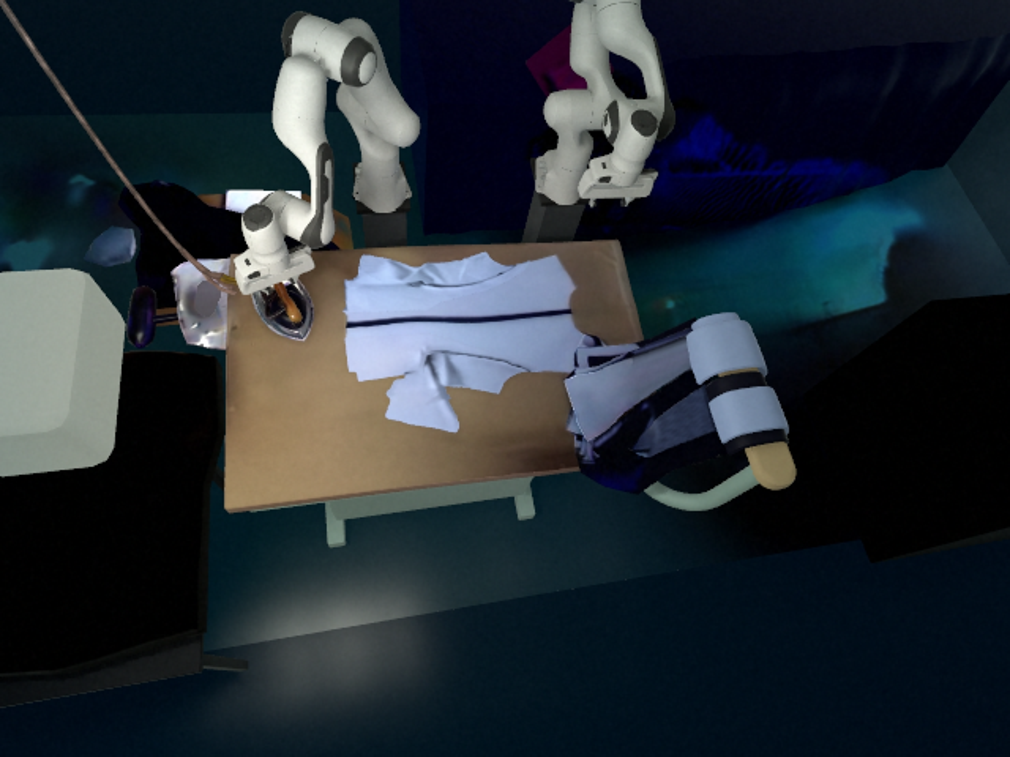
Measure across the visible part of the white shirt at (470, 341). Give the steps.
Actual size ≈ 69.5 cm
Edges: (345, 345), (580, 339)
Size in the image = √((580 − 345)² + (345 − 339)²) = 235 px
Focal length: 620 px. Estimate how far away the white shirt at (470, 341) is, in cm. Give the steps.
Depth = focal length × actual size / size in the image = 620 × 69.5 / 235 = 183.4 cm
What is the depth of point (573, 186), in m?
2.058
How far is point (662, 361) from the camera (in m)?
1.633
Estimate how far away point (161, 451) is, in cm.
162.4
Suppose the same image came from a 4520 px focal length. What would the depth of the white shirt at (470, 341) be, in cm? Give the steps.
Depth = focal length × actual size / size in the image = 4520 × 69.5 / 235 = 1336.8 cm
